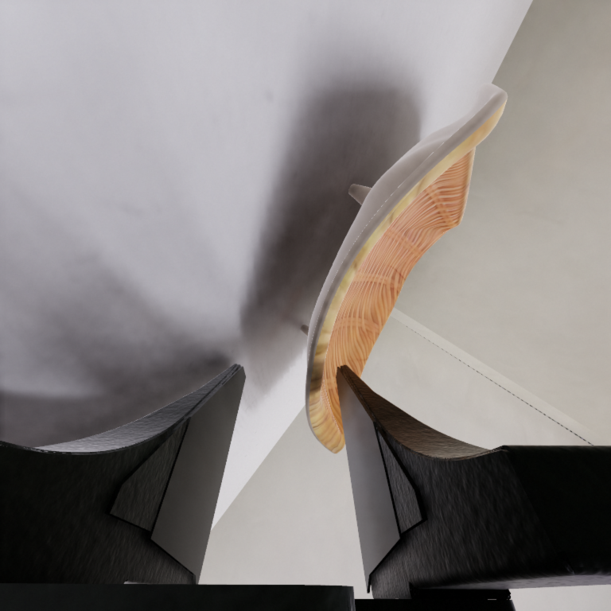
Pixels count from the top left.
Looking at point (x=148, y=267) and the triangular dish at (x=421, y=216), the one further back is the triangular dish at (x=421, y=216).
Looking at point (x=87, y=326) and point (x=373, y=402), the one further back is point (x=373, y=402).
Looking at point (x=187, y=260) and point (x=303, y=200), the one further back is point (x=303, y=200).
From point (x=359, y=275) to the triangular dish at (x=421, y=216) it is three inches.
From where the picture was taken, point (x=370, y=268) is about nine inches away.
Point (x=359, y=275) lies at roughly nine inches from the camera.
